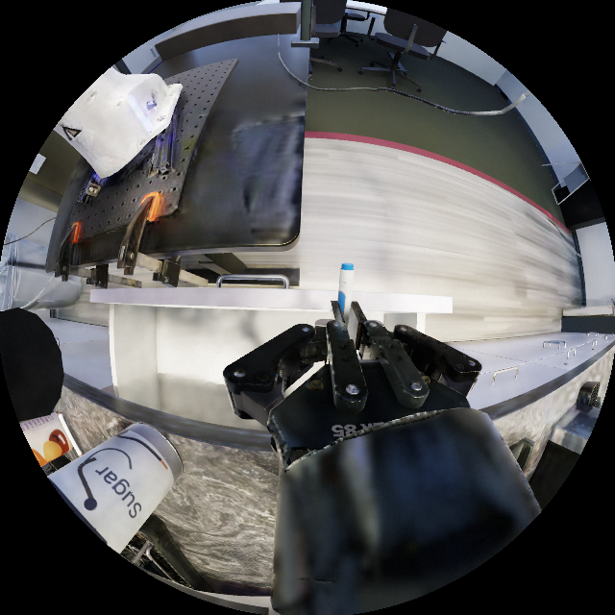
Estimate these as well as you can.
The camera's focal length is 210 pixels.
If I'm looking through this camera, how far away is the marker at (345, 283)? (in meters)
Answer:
The camera is 0.150 m from the marker at (345, 283).
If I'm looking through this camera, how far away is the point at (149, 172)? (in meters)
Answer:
The camera is 0.203 m from the point at (149, 172).
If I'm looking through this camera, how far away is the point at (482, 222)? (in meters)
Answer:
The camera is 1.041 m from the point at (482, 222).
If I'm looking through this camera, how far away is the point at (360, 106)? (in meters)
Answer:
The camera is 1.075 m from the point at (360, 106).
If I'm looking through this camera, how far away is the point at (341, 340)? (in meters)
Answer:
The camera is 0.099 m from the point at (341, 340).
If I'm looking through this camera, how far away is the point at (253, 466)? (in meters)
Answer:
The camera is 0.155 m from the point at (253, 466).
